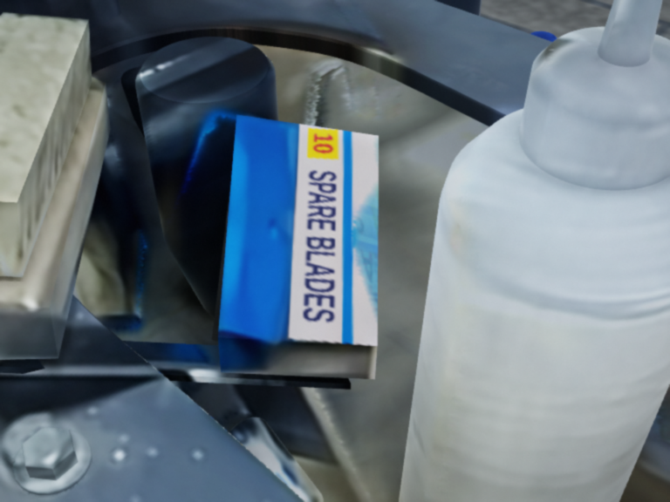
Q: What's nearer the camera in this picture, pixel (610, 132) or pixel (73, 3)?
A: pixel (610, 132)
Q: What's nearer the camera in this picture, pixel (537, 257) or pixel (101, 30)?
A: pixel (537, 257)
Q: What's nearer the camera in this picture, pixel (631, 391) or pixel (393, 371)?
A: pixel (631, 391)
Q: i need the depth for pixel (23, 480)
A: approximately 200 millimeters
